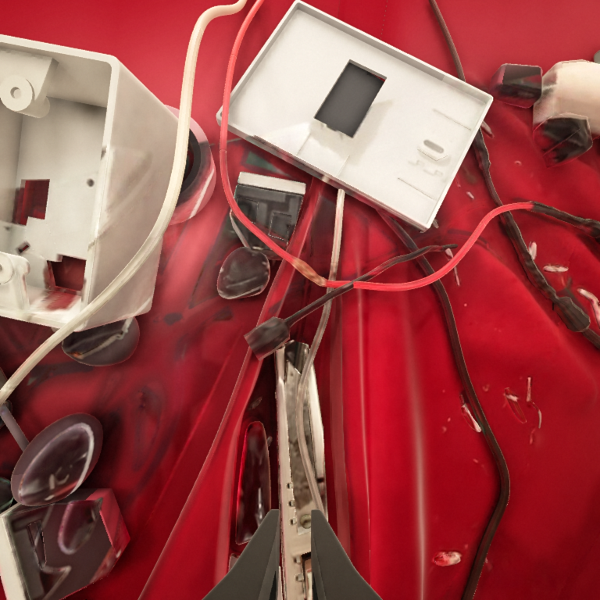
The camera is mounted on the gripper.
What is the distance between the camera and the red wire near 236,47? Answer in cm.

17.9

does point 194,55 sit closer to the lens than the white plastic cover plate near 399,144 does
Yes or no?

yes

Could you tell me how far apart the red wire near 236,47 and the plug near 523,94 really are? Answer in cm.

17.8

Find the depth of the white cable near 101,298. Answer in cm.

11.3

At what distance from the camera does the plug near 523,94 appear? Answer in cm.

20.6

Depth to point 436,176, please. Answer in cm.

17.4

